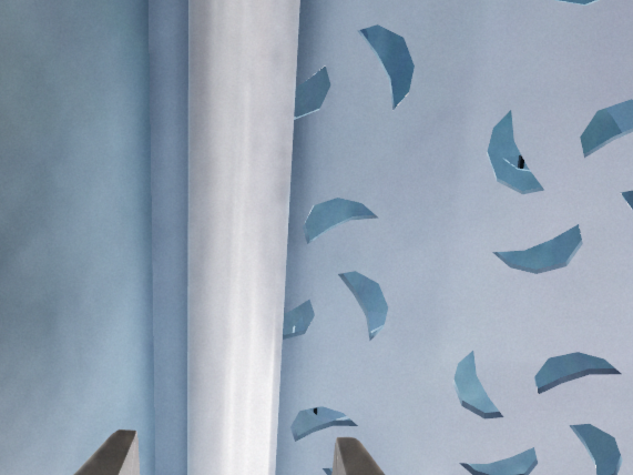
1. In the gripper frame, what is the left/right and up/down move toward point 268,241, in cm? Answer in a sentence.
Shift 0.5 cm to the right and 2.7 cm up.
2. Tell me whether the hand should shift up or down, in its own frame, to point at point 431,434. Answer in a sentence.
To aim directly at point 431,434, the end effector must shift, in its own frame, down.
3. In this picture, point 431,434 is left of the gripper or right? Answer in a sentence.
Pretty sure it's right.
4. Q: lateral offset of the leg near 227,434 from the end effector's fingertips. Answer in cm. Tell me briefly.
0.2 cm to the left, more or less.
